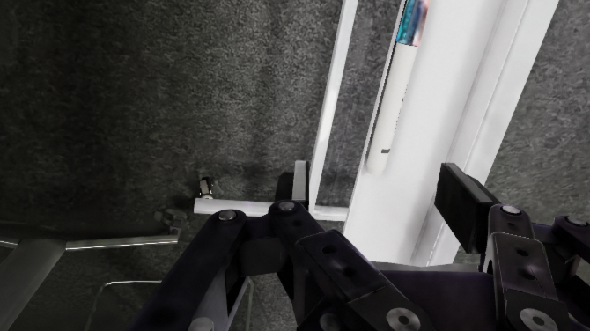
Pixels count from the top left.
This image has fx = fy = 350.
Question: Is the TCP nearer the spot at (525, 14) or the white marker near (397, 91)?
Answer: the white marker near (397, 91)

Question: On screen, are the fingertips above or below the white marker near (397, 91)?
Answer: below

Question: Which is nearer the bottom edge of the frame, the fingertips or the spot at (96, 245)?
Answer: the spot at (96, 245)

